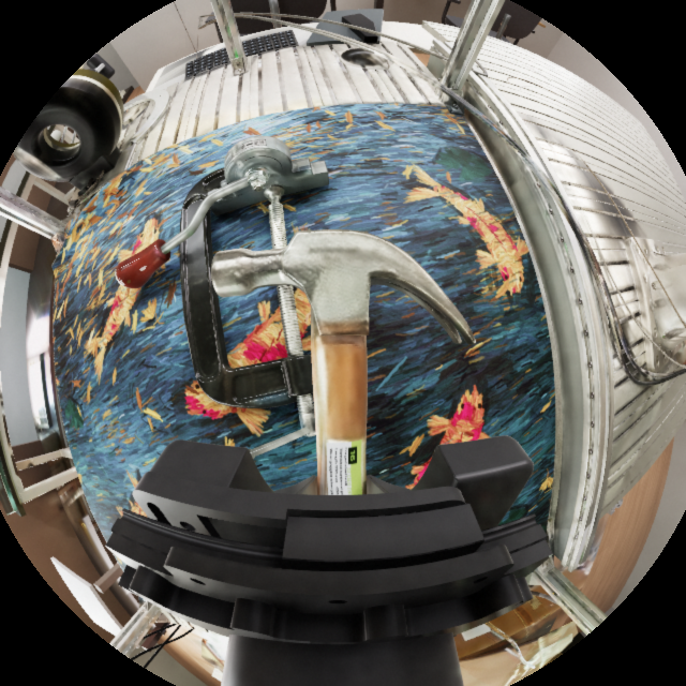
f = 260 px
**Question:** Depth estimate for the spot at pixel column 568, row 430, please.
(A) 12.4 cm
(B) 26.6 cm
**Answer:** B

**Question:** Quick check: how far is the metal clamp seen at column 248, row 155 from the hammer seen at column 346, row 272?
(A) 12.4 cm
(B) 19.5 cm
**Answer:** B

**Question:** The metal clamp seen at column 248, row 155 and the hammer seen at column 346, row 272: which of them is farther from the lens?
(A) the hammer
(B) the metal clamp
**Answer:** B

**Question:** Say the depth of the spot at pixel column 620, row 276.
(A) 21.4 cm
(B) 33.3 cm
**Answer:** A

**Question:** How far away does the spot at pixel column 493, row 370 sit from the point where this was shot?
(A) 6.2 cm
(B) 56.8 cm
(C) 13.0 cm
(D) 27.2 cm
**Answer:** D

